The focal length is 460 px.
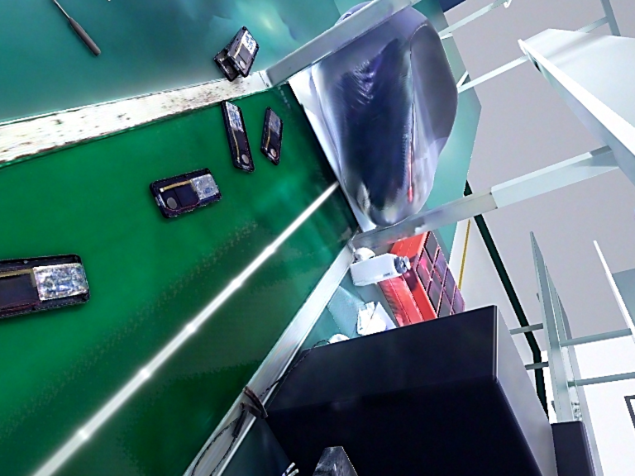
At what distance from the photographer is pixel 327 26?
1.53 meters

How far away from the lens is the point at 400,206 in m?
1.06

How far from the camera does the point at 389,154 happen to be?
1034 millimetres

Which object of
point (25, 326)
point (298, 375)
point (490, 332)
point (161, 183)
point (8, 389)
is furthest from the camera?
point (298, 375)

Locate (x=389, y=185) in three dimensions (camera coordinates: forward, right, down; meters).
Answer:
(1.050, 0.163, -0.118)

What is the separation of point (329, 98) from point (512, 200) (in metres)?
0.46

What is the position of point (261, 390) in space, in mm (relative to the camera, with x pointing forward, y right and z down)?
(693, -84, 229)

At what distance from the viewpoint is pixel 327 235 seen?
1.05m

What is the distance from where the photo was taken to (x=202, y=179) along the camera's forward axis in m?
0.72

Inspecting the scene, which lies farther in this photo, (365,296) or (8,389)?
(365,296)

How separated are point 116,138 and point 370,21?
56.9 cm

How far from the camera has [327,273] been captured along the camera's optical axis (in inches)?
38.75

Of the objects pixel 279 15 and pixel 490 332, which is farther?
pixel 279 15

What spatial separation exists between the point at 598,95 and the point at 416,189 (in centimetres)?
58.9

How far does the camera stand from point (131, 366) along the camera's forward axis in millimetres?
526

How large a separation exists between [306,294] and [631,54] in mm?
1392

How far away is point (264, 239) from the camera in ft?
2.73
